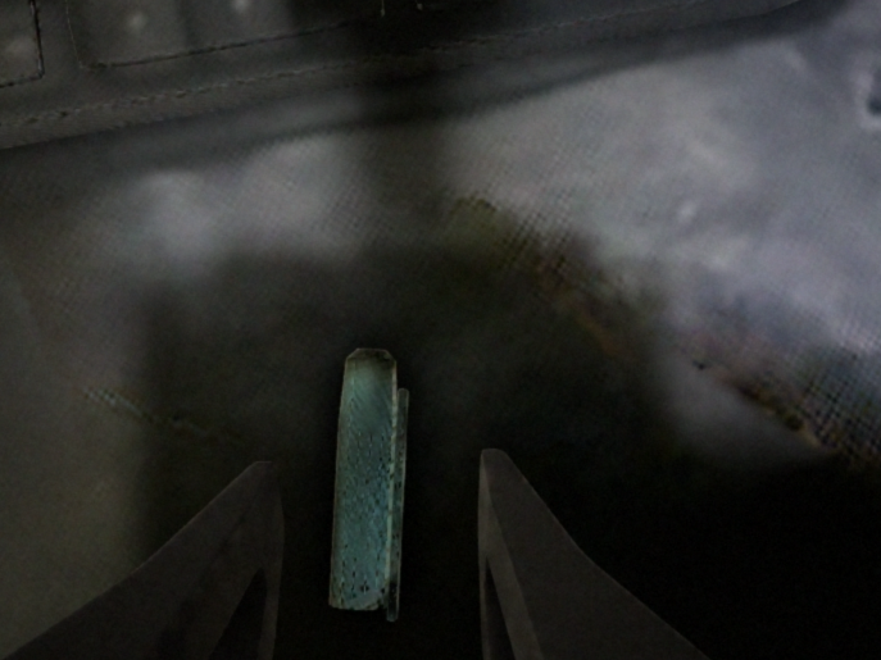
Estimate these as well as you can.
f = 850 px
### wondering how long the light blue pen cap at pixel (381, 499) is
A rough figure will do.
5 centimeters

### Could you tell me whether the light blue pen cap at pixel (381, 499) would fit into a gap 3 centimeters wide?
Yes

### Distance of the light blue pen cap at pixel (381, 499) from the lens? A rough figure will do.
16 centimeters

